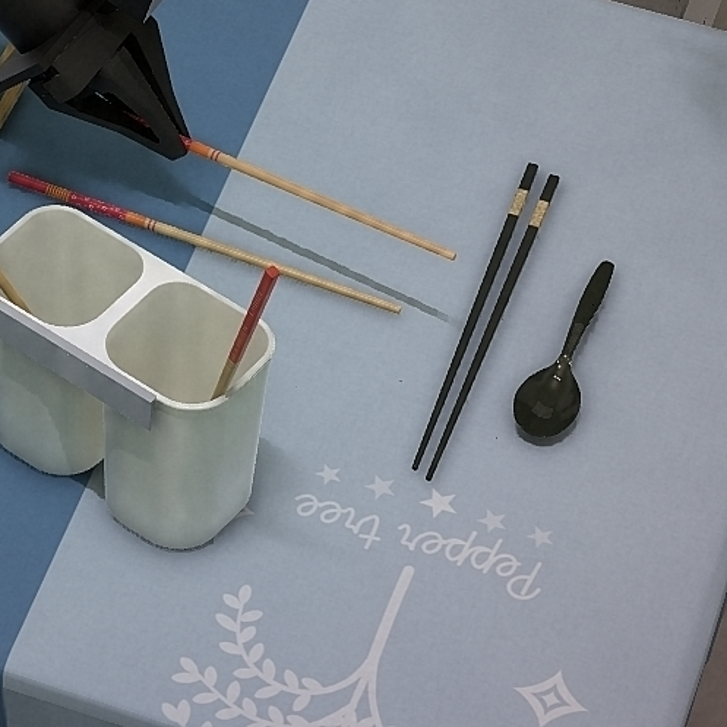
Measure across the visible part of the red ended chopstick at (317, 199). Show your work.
Actual size ≈ 16.5 cm
Endpoints: (184, 142), (454, 258)
Size in the image = √((454 − 184)² + (258 − 142)²) = 294 px
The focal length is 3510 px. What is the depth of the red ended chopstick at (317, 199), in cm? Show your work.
Distance from the camera = focal length × actual size / size in the image = 3510 × 16.5 / 294 = 197.0 cm
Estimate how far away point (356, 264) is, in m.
1.928
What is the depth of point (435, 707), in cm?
172.9
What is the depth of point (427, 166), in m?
1.981
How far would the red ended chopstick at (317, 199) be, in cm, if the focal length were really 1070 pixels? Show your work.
Distance from the camera = focal length × actual size / size in the image = 1070 × 16.5 / 294 = 60.1 cm
